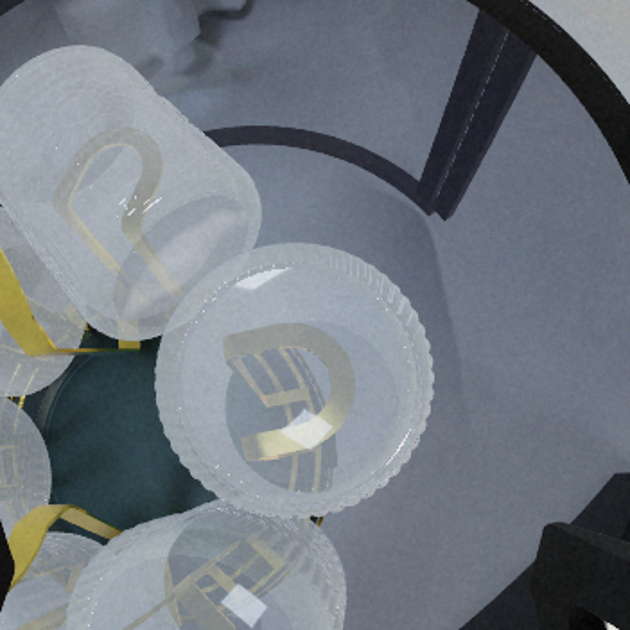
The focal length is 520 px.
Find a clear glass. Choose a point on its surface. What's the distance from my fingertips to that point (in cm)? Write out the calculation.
Where the fingertips would meet: pixel (259, 570), depth ~ 7.2 cm
Clear glass: pixel (270, 370), depth ~ 12.4 cm
Ahead = object depth - fingertip depth = 12.4 - 7.2 = 5.2 cm
Right of the fingertips ~ -0.2 cm
Down from the fingertips ~ -2.4 cm
Total distance = sqrt(ahead**2 + right**2 + down**2) = sqrt(5.2**2 + (-0.2)**2 + (-2.4)**2) = 5.7 cm
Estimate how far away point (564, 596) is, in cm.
6.0
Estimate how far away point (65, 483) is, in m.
0.259
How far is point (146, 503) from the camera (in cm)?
25.8
